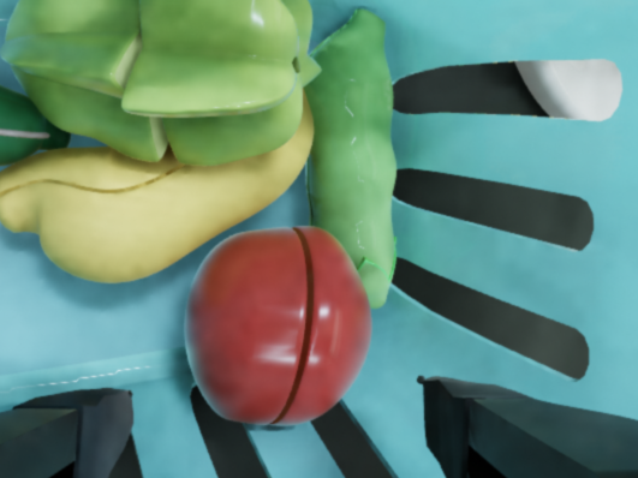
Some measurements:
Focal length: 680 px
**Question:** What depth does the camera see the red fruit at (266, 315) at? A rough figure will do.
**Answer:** 17 cm.

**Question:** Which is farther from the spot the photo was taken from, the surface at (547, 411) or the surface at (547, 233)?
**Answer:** The surface at (547, 233).

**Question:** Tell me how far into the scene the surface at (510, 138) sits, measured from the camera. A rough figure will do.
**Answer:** 18 cm.

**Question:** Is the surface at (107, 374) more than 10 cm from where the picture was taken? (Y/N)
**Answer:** Y.

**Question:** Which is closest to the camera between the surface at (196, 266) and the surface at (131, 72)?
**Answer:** The surface at (131, 72).

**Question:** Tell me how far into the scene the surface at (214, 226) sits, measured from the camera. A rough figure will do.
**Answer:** 18 cm.

